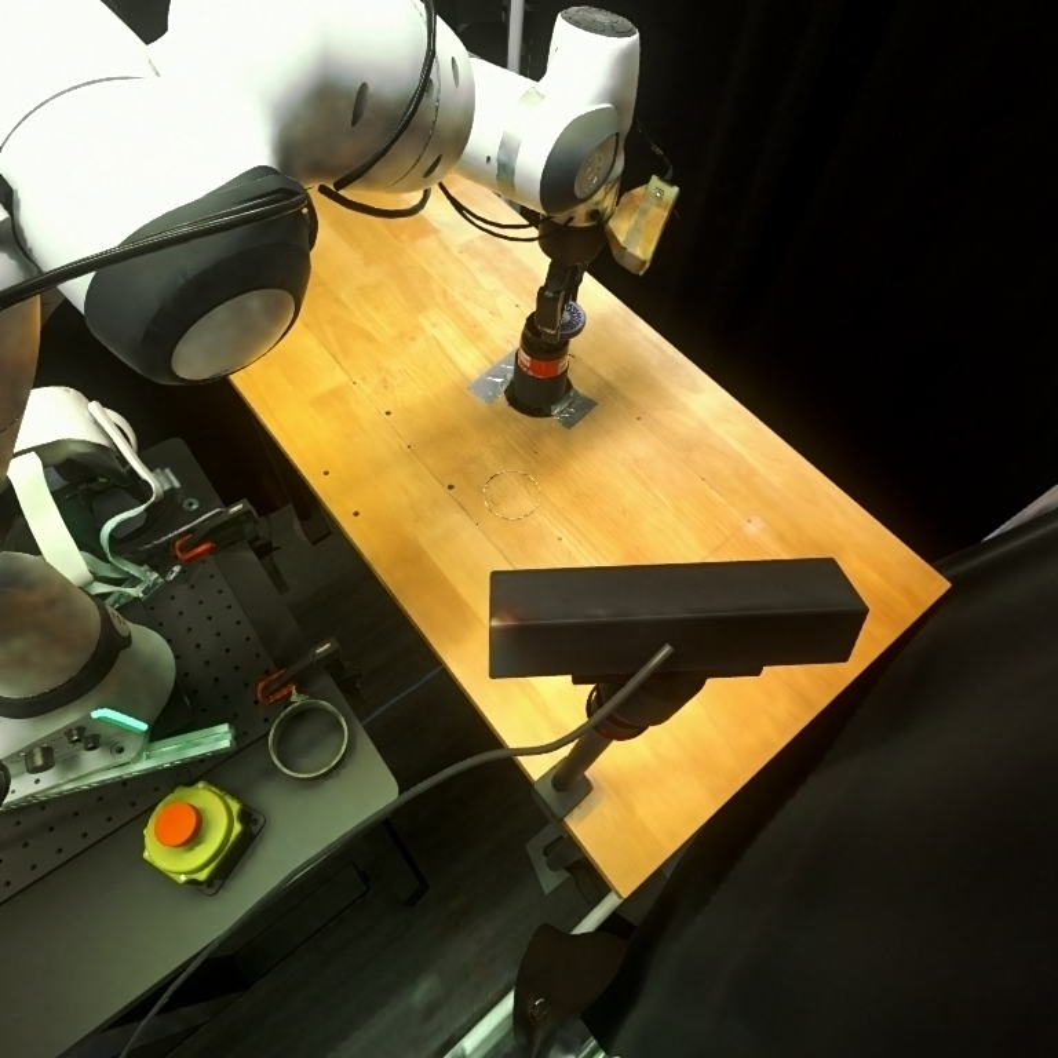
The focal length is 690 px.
Q1. From this photo, how wide is the beige tape roll at (342, 752)? In m, please.
A1. 0.085

Q2. What width must the gripper clear to close on the emergency stop button at (212, 847)? In m, please.
A2. 0.103

Q3. What's the depth to the emergency stop button at (212, 847)? In m, please.
A3. 0.668

Q4. what is distance of the beige tape roll at (342, 752) to the camera
In m, please.
A4. 0.758

